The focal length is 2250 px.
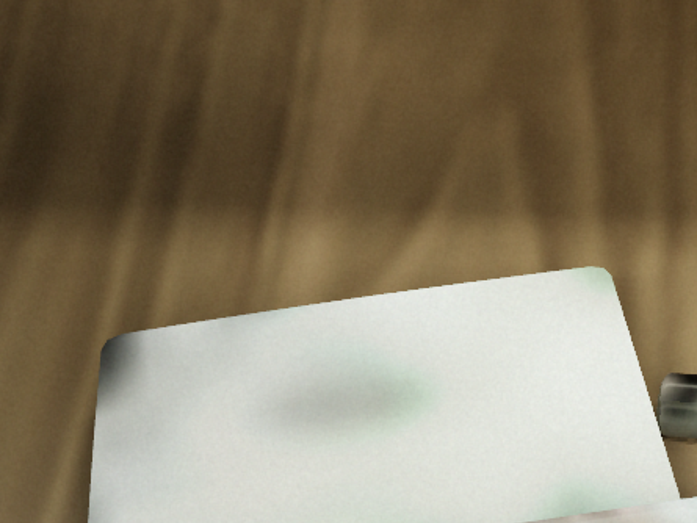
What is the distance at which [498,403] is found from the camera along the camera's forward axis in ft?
0.84

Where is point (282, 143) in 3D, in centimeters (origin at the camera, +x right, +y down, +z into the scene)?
(-0.9, -1.6, 30.2)

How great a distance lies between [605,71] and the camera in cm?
30.4

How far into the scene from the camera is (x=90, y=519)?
25.2cm

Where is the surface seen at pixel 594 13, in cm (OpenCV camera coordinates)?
(3.4, -3.4, 31.2)

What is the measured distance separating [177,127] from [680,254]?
7.1cm

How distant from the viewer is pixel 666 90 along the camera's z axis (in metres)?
0.30

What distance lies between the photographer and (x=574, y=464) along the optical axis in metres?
0.25

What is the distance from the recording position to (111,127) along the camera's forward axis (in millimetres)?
308

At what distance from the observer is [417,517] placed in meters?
0.24

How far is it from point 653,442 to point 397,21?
0.09 meters

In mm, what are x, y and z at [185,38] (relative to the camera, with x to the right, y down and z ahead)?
(-23, -31, 318)

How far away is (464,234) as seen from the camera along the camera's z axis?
0.29 metres

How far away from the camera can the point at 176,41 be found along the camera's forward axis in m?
0.32
